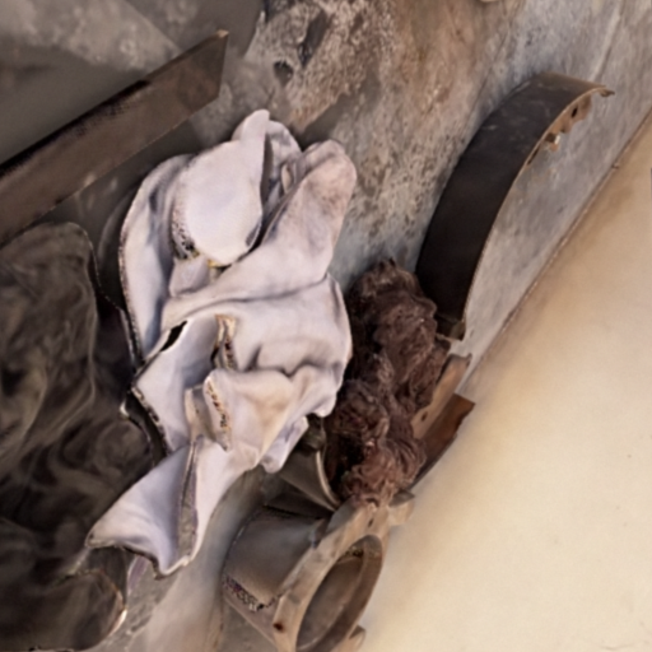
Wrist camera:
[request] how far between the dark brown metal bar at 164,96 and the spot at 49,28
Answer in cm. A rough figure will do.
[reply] 5 cm
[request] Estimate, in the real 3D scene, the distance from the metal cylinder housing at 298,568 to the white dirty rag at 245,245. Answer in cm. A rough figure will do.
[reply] 20 cm
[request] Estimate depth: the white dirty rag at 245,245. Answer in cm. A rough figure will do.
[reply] 35 cm
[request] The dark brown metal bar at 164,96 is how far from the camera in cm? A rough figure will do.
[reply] 32 cm
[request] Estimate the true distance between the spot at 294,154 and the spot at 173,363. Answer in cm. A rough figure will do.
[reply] 11 cm
